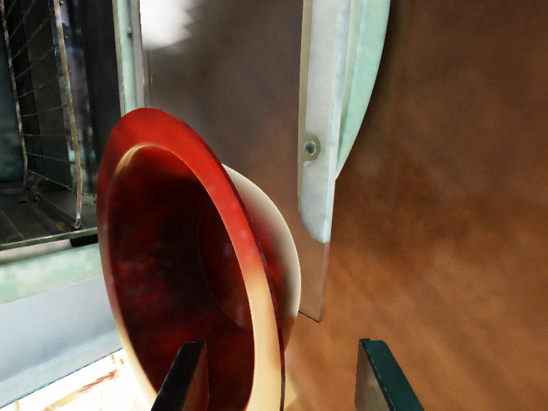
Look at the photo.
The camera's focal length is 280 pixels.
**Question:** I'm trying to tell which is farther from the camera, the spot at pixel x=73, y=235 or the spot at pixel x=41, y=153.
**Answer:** the spot at pixel x=41, y=153

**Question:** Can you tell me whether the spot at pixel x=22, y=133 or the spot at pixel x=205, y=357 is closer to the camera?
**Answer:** Looks like the spot at pixel x=205, y=357.

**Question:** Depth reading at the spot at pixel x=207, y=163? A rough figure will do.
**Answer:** Close to 3 inches.

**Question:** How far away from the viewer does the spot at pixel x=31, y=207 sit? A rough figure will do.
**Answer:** The depth is 11 inches.

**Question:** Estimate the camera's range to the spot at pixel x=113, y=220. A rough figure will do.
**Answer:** Estimated at 6 inches.

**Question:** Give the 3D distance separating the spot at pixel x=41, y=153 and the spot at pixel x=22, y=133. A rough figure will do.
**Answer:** About 1 inch.

